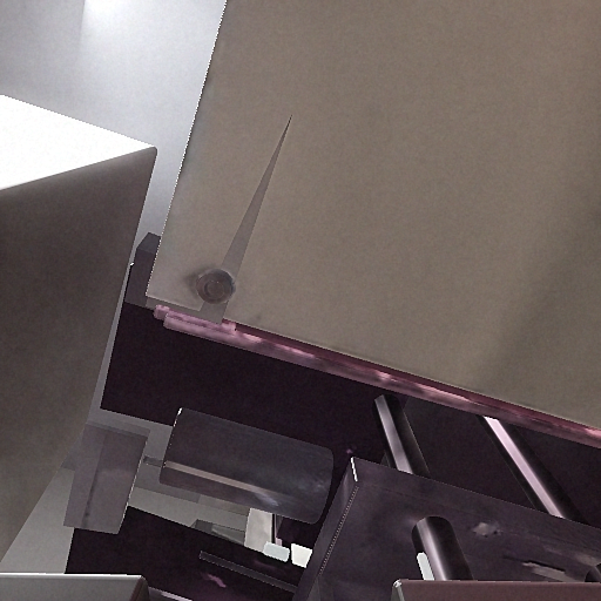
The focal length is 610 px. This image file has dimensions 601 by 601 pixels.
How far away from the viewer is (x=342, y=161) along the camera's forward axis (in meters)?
0.139

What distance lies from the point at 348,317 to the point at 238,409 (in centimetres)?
56.4

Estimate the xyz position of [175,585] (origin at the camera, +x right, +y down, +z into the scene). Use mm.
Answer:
(-157, 359, 772)

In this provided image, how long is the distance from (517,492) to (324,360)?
2.173ft

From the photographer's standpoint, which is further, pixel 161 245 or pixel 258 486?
pixel 258 486

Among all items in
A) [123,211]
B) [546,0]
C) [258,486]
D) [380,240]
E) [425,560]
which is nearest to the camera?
[546,0]

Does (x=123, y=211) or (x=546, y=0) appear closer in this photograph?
(x=546, y=0)

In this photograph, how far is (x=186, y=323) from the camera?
15.9 centimetres

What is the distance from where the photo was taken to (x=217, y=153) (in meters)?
0.138

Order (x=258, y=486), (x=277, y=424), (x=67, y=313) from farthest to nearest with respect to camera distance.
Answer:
(x=67, y=313), (x=277, y=424), (x=258, y=486)

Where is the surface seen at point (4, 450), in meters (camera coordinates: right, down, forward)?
(-0.383, 0.194, 0.793)

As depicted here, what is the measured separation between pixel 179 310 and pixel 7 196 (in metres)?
0.464

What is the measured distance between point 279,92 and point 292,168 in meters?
0.017

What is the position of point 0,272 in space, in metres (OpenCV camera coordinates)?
(-0.288, -0.026, 0.588)

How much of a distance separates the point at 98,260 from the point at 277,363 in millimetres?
450

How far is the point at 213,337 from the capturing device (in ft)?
0.529

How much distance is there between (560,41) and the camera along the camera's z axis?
0.126 meters

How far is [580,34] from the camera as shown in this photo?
12.6 cm

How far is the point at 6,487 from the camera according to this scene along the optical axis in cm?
86.4

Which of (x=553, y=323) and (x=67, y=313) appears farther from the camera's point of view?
(x=67, y=313)

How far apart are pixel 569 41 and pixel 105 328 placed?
1.223 metres

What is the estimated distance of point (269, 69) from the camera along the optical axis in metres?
0.129

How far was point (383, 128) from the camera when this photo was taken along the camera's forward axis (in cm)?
13.5
